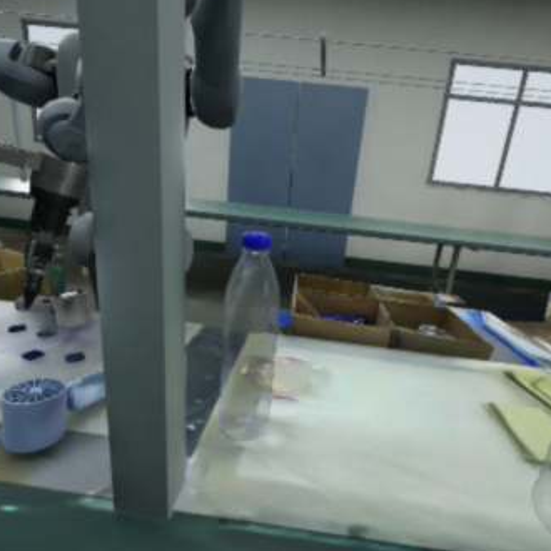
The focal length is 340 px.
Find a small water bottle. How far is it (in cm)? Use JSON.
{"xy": [247, 284], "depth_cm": 33.8}
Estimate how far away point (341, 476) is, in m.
0.36
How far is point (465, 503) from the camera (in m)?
0.34
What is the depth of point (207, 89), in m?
0.69
